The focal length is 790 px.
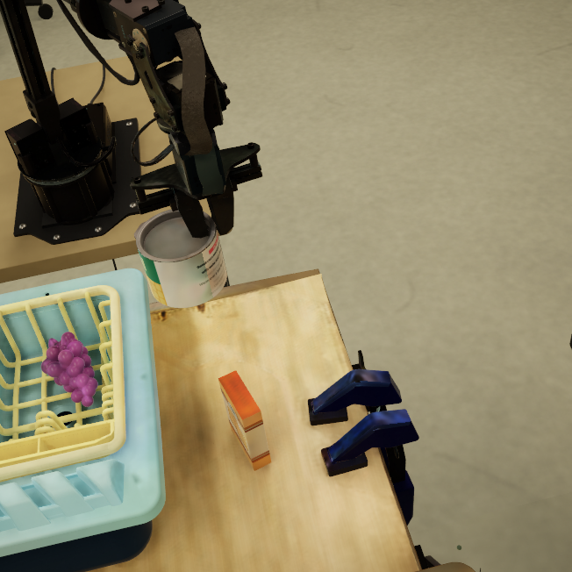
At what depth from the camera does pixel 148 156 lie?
41.49 inches

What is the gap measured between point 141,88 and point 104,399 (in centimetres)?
69.3

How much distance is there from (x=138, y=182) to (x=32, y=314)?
0.629 feet

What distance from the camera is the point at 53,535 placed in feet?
1.79

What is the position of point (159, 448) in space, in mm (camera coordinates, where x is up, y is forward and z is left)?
(-120, 588, 94)

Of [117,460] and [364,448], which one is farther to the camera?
[364,448]

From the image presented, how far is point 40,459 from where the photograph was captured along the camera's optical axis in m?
0.58

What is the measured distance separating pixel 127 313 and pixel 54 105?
0.31m

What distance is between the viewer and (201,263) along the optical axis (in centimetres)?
62.3

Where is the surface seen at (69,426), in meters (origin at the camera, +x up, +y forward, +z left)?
(-0.120, 0.677, 0.184)

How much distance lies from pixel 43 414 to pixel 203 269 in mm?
170

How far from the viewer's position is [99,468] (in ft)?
1.82

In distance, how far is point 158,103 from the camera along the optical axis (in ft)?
1.76

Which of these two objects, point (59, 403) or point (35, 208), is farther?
point (35, 208)

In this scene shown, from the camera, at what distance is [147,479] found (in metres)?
0.57

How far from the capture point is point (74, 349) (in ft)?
2.21

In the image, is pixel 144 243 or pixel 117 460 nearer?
pixel 117 460
